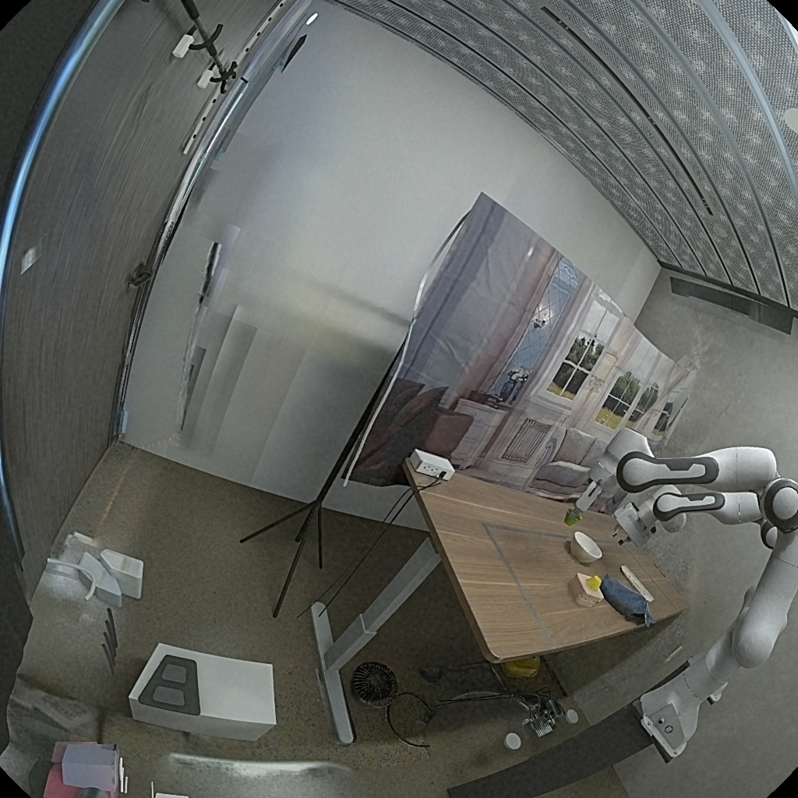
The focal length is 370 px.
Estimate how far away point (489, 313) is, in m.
1.05
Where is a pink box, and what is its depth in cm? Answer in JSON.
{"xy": [587, 600], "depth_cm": 92.4}
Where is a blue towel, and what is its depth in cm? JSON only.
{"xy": [632, 599], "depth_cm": 96.0}
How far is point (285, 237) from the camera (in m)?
1.47
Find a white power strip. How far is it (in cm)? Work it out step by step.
Location: (433, 469)
Edges: (409, 458), (453, 473)
Size in pixels = √((453 − 409)² + (473 − 458)²) = 46 px
Physical size ≈ 15.9 cm
Distance = focal length × physical size / size in pixels = 370 × 15.9 / 46 = 127.9 cm
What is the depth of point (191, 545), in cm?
139.6
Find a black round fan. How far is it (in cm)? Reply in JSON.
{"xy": [372, 687], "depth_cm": 114.7}
